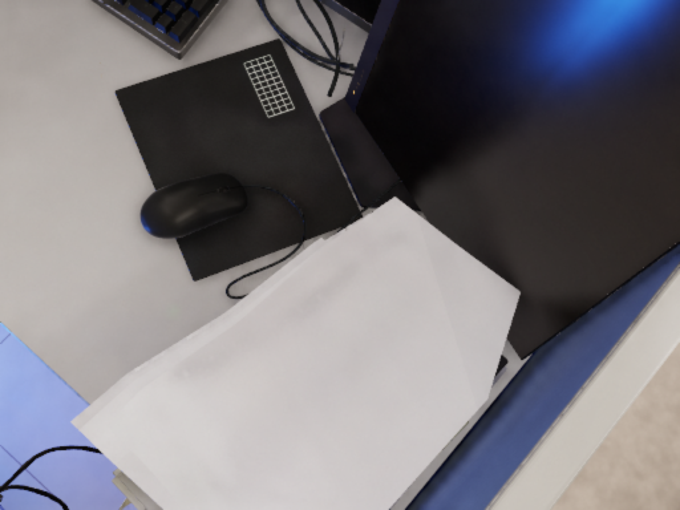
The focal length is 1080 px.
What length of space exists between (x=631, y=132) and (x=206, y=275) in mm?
533

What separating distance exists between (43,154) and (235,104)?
0.739 feet

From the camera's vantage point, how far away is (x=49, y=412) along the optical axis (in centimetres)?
184.2

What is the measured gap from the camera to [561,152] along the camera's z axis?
91.4 cm

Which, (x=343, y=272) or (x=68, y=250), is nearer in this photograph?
(x=343, y=272)

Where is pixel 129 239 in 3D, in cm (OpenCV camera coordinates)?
(-23.2, -1.7, 119.0)

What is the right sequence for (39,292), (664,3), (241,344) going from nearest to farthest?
(664,3) < (241,344) < (39,292)

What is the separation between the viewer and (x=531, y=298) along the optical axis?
3.570 feet

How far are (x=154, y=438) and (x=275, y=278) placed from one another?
0.199 m

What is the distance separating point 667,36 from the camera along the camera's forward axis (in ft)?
2.407

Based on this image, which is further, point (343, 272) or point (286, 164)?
point (286, 164)

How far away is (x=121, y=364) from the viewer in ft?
3.761

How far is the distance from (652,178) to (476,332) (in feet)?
1.022

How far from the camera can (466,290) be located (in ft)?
3.612

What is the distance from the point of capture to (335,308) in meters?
1.084

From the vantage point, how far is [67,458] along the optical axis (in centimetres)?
182.2

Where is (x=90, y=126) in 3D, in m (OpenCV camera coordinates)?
(-0.282, -0.145, 1.225)

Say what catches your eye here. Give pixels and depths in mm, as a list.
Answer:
- black mouse (169, 210): 1169 mm
